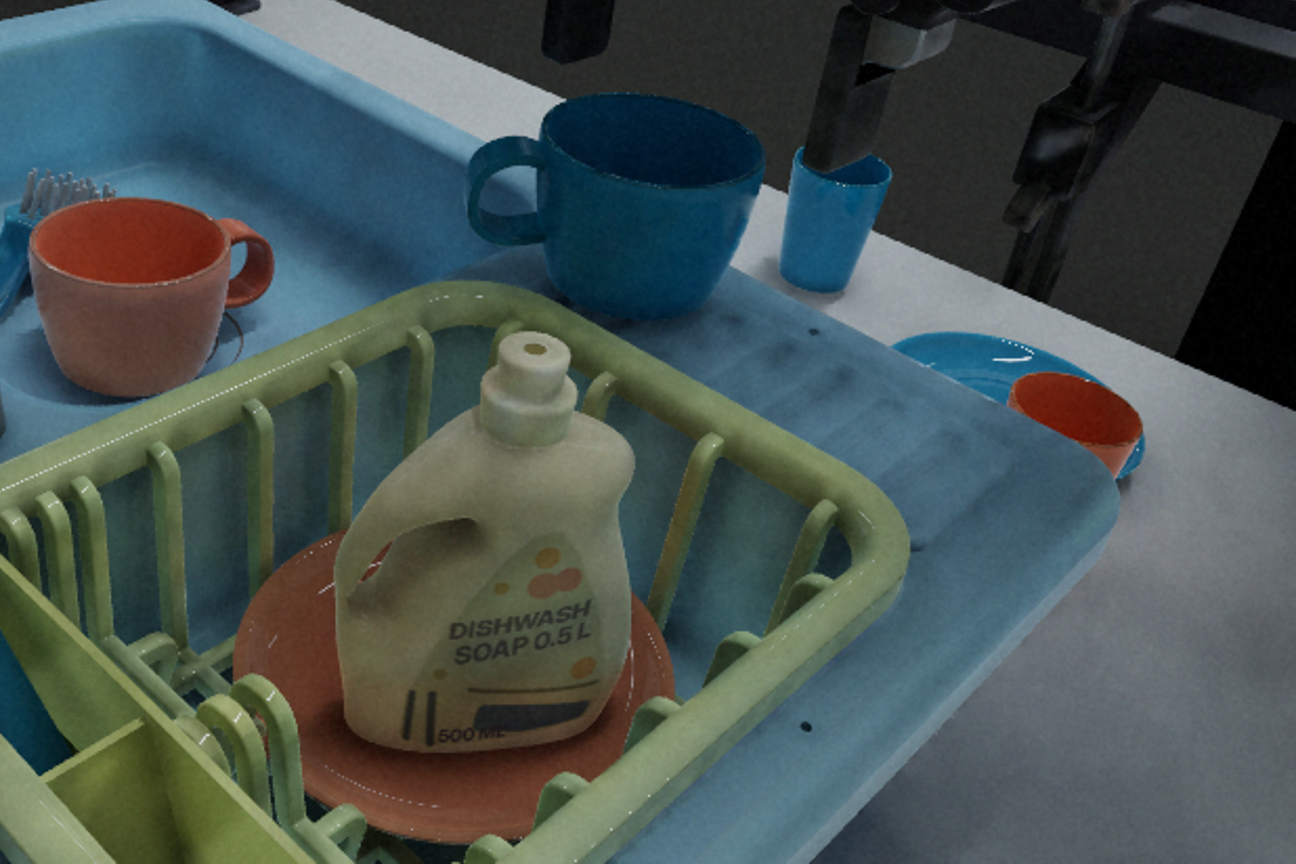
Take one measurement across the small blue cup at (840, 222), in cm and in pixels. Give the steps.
Real size ≈ 3.6 cm
Edges: (784, 214), (872, 227)
Size in pixels = √((872 − 784)² + (227 − 214)²) = 89 px
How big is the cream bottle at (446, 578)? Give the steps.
Real size ≈ 6.0 cm
Edges: (333, 575), (628, 583)
Size in pixels = √((628 − 333)² + (583 − 575)²) = 295 px
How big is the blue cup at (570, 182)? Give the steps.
Real size ≈ 7.0 cm
Edges: (476, 151), (741, 239)
Size in pixels = √((741 − 476)² + (239 − 151)²) = 279 px
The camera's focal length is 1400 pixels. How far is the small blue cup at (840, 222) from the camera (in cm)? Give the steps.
Distance = focal length × real size ÷ size in pixels = 1400 × 3.6 ÷ 89 = 56.6 cm
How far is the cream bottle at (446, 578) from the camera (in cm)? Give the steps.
Distance = focal length × real size ÷ size in pixels = 1400 × 6.0 ÷ 295 = 28.5 cm
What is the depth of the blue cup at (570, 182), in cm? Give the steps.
Distance = focal length × real size ÷ size in pixels = 1400 × 7.0 ÷ 279 = 35.1 cm
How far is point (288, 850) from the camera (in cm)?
21.1
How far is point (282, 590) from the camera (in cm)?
32.8
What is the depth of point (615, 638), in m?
0.293
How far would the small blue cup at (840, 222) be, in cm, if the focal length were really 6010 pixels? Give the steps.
Distance = focal length × real size ÷ size in pixels = 6010 × 3.6 ÷ 89 = 243.1 cm
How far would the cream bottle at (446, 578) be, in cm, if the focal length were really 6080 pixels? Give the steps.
Distance = focal length × real size ÷ size in pixels = 6080 × 6.0 ÷ 295 = 123.7 cm
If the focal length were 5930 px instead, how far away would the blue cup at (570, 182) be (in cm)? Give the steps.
Distance = focal length × real size ÷ size in pixels = 5930 × 7.0 ÷ 279 = 148.8 cm
